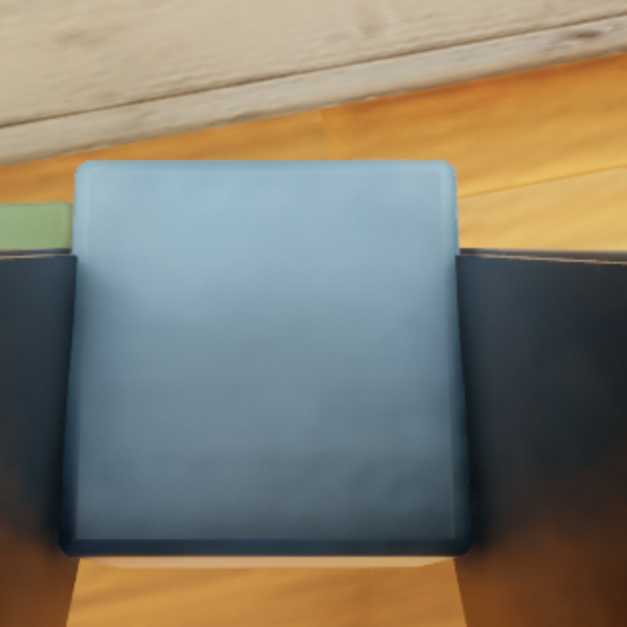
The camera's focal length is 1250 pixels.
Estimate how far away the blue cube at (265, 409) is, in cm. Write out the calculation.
Actual size ≈ 2.9 cm
Edge pixels: (265, 160), (265, 566)
Size in pixels = 566 − 160 = 406 px
Depth = focal length × actual size ÷ size in pixels = 1250 × 2.9 ÷ 406 = 8.9 cm
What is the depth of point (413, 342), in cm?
9.0
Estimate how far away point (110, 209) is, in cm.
9.3
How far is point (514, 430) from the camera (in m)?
0.075
